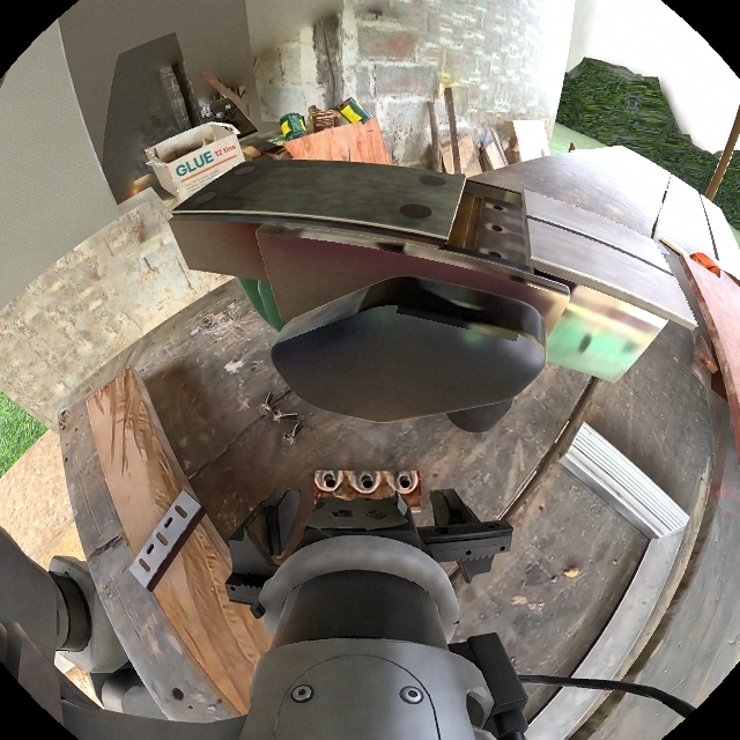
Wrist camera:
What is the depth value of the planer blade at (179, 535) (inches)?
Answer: around 6.6 in
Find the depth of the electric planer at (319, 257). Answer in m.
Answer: around 0.126 m
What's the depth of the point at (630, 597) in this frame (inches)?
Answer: around 5.7 in
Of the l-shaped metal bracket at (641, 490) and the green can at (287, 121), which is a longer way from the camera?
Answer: the green can
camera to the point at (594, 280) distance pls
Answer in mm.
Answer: around 103 mm
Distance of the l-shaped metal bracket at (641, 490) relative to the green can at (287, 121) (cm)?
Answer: around 143.8 cm
